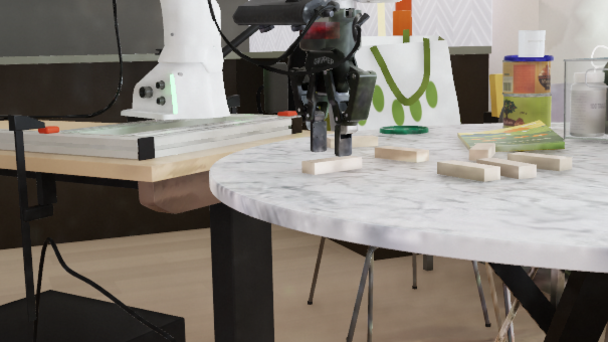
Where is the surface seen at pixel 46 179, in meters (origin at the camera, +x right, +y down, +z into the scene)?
(-0.471, 0.016, 1.462)

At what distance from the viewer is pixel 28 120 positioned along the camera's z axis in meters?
1.419

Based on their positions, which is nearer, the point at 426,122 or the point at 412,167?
the point at 412,167

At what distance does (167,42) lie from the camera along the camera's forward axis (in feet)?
5.031

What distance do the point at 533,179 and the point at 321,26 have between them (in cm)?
29.3

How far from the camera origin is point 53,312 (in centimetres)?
203.9

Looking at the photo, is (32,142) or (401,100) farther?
(401,100)

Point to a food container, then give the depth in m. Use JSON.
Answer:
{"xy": [522, 73], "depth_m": 1.403}

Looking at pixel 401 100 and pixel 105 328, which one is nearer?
pixel 105 328

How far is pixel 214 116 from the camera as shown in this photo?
1.535 m

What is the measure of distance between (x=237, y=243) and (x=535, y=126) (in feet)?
1.938

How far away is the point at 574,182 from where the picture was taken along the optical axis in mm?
858

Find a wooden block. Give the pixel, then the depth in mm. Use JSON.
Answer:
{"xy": [487, 148], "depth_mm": 1044}

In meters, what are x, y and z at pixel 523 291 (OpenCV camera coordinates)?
(0.307, 0.168, 1.122)

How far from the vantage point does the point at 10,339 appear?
184.7 cm

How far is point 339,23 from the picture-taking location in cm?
91.4

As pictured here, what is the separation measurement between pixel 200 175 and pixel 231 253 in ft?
0.651

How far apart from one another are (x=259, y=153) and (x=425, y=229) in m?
0.555

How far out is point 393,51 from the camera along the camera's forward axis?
8.285 feet
